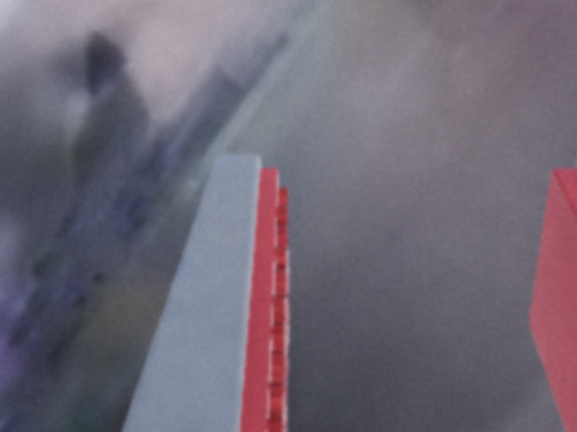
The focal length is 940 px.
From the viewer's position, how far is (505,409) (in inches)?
45.84

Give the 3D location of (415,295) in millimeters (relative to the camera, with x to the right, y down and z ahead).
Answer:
(147, 92, 1099)

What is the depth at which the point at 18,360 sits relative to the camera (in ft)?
3.687

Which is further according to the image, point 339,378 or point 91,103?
point 339,378

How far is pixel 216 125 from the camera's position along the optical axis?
3.318 ft

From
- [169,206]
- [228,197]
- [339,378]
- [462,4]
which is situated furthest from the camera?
[339,378]

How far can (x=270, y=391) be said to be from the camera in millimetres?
74

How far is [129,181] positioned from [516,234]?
43.8 cm

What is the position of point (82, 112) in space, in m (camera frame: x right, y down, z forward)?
(-0.219, -0.110, 1.003)

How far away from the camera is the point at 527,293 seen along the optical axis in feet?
3.610

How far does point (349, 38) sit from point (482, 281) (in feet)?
1.071

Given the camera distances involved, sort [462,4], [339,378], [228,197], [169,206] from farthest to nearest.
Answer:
[339,378], [169,206], [462,4], [228,197]

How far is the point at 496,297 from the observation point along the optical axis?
1.102 meters

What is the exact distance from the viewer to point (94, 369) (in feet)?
3.709

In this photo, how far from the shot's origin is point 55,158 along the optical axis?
1023 millimetres

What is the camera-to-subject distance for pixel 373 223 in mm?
1061

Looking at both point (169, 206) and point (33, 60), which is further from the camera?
point (169, 206)

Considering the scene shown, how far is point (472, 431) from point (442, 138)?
15.29 inches

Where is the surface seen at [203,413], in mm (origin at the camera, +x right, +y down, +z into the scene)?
(-6, 14, 68)

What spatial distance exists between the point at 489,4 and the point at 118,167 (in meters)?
0.430

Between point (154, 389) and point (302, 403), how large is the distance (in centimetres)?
110.7

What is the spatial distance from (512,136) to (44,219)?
1.718 feet

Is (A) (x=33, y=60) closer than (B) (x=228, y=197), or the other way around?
(B) (x=228, y=197)
